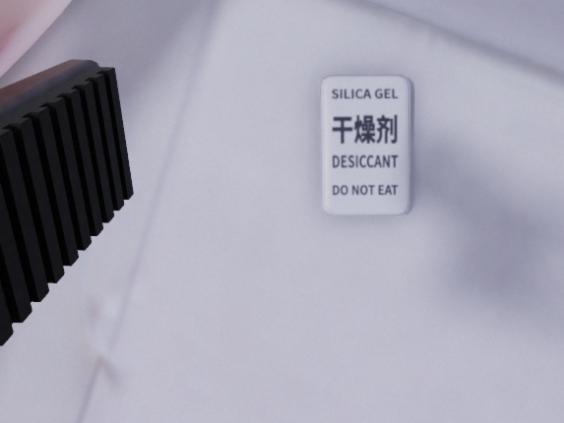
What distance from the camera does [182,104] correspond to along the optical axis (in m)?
0.211

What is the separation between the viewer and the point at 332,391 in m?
0.211

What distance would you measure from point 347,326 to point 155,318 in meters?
0.064

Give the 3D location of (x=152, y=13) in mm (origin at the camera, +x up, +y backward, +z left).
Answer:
(63, -210, 41)

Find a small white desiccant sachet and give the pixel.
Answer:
(372,105)

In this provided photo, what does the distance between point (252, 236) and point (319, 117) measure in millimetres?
44

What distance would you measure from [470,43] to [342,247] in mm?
77

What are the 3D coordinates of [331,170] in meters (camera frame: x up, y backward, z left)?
(0.013, -0.202, -0.016)

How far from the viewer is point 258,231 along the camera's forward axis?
0.210 m

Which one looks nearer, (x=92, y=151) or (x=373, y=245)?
(x=92, y=151)

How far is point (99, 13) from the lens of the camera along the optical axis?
212mm

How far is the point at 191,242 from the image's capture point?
8.39 inches

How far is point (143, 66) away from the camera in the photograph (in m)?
0.211

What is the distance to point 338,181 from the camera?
20.2cm

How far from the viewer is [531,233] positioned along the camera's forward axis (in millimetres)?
200

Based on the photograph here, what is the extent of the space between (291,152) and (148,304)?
0.227 ft

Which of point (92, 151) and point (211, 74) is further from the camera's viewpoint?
point (211, 74)
